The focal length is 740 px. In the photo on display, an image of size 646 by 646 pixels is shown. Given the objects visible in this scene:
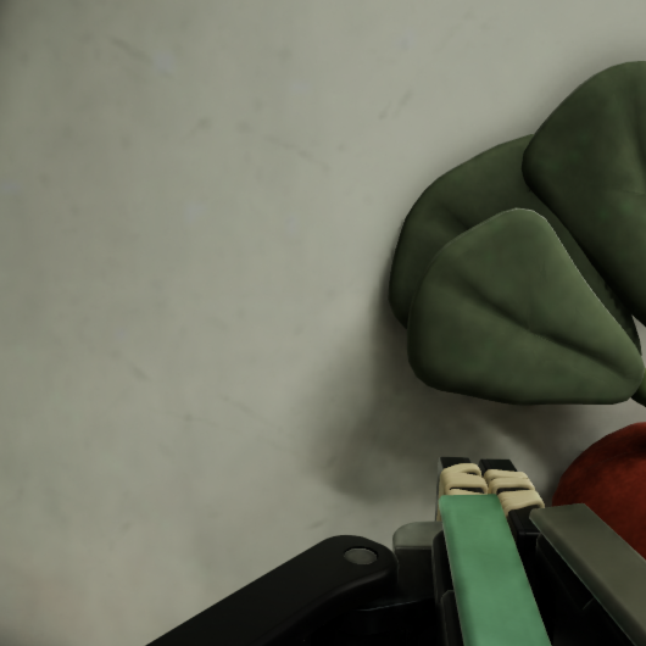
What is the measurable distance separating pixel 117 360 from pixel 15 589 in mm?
86

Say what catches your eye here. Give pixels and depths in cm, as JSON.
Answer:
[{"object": "radish plush toy", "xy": [611, 205], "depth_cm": 20.4}]

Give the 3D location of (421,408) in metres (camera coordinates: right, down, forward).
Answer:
(0.032, 0.028, 0.240)

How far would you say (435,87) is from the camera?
0.678ft

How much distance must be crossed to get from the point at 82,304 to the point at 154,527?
7.7 centimetres

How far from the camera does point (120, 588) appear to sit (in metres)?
0.243

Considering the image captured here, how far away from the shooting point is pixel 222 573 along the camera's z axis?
0.248 metres

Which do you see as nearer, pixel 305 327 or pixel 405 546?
pixel 405 546

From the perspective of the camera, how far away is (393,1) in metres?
0.198

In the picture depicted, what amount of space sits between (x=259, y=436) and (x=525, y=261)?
99 mm

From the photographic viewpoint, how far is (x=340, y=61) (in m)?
0.200

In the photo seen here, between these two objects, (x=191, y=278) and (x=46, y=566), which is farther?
(x=46, y=566)

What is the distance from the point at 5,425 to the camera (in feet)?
0.717

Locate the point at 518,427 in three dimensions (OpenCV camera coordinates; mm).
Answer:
(67, 35, 248)

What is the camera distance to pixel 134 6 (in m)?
0.188

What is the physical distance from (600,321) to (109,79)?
14.3 centimetres

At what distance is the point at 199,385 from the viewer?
22.4 centimetres

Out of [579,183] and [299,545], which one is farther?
[299,545]
